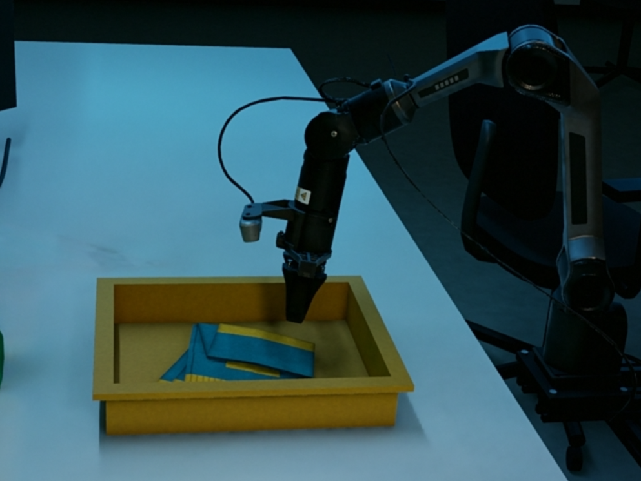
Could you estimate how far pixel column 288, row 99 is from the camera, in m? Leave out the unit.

1.35

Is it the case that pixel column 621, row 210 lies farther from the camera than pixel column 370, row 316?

Yes

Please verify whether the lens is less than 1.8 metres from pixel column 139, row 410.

Yes

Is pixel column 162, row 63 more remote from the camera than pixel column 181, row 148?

Yes

